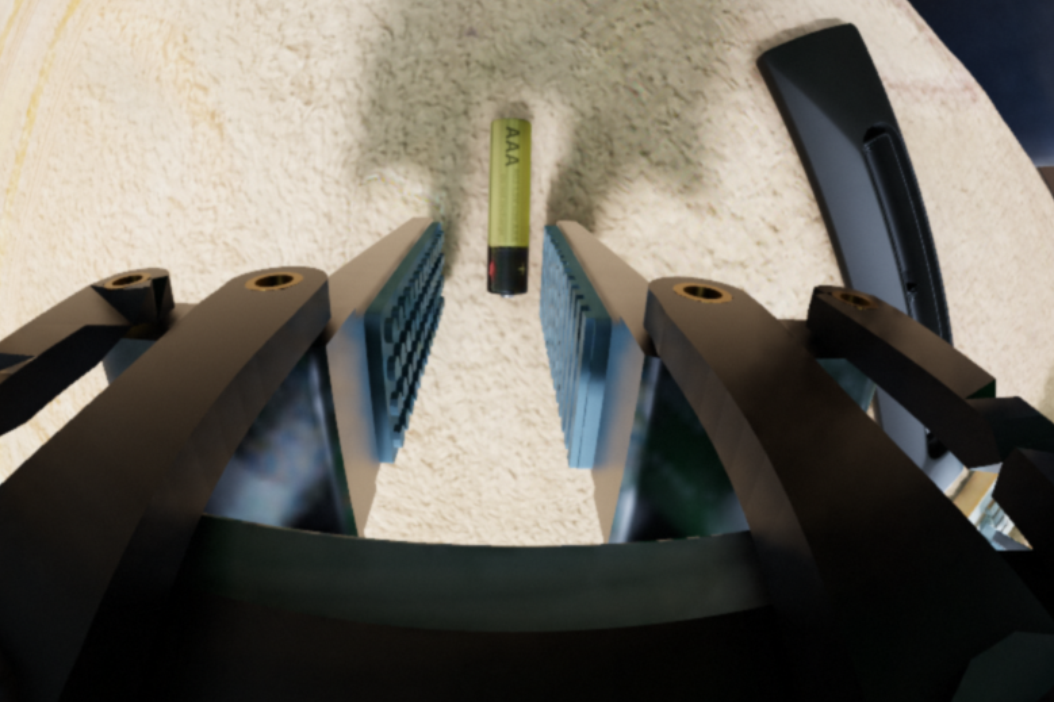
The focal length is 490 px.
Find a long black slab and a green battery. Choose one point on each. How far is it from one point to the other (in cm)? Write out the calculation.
Long black slab: at (881, 259), depth ~ 11.3 cm
Green battery: at (516, 130), depth ~ 11.0 cm
Offset across the image ~ 11.0 cm
Depth offset = 11.3 - 11.0 = 0.3 cm
Straight-line distance = sqrt(offset across the image**2 + depth offset**2) = sqrt(11.0**2 + 0.3**2) = 11.0 cm
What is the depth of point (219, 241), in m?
0.123
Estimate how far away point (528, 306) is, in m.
0.128
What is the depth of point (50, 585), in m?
0.010
